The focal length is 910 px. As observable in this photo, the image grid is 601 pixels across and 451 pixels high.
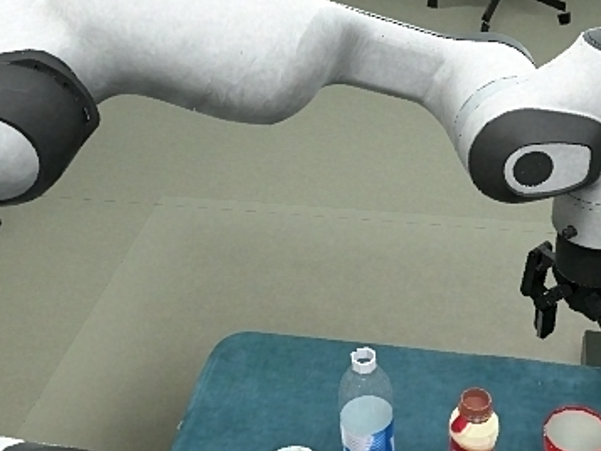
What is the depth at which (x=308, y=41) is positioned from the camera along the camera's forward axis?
653 millimetres

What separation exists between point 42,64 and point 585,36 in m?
0.407

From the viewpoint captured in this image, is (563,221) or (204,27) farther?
(563,221)

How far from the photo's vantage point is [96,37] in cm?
62.4

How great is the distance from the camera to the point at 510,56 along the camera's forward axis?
2.535 feet

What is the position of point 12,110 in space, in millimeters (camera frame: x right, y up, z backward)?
(-180, 72, -599)

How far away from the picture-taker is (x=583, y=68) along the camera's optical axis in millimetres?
699

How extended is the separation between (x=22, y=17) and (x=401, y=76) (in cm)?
30.8

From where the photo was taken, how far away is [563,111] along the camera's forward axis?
0.700 meters

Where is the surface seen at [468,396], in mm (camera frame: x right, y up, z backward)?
(187, -190, -999)

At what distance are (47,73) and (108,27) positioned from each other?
0.161 feet

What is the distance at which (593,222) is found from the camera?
76.2 centimetres

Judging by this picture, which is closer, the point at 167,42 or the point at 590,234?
the point at 167,42

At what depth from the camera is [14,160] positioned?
61.1cm

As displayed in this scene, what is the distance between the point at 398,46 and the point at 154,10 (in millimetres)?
236

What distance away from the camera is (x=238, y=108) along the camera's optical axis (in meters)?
0.660
